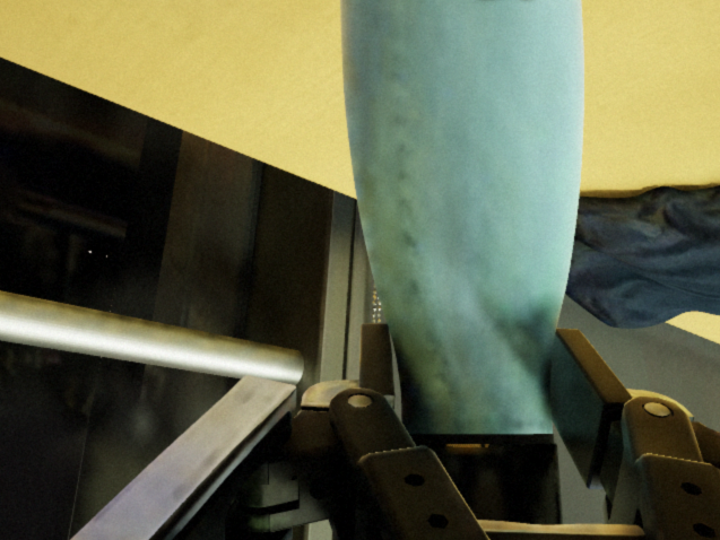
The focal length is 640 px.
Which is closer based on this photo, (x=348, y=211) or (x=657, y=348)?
(x=348, y=211)

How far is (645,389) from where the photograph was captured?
1.045 metres

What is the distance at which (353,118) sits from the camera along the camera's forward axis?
6.58 inches

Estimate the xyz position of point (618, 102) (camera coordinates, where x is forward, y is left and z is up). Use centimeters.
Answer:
(46.1, -18.6, 12.0)

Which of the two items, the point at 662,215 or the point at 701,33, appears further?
the point at 662,215

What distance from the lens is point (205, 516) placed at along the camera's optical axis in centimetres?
9.3

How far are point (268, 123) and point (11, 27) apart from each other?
0.186 metres

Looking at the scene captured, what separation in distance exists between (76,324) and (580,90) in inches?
18.48

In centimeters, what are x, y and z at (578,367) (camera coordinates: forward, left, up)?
(14.6, -4.9, -2.2)

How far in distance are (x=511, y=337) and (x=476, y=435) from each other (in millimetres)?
23

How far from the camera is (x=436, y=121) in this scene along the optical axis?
146mm

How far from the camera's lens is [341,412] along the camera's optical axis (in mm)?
118

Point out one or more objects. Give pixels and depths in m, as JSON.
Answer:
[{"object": "light blue bottle", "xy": [500, 139], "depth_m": 0.144}]

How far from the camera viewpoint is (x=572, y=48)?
0.158 metres

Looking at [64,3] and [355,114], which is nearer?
[355,114]

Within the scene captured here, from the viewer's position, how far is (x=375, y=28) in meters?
0.159

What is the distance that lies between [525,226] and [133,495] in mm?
97

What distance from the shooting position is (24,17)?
0.409 meters
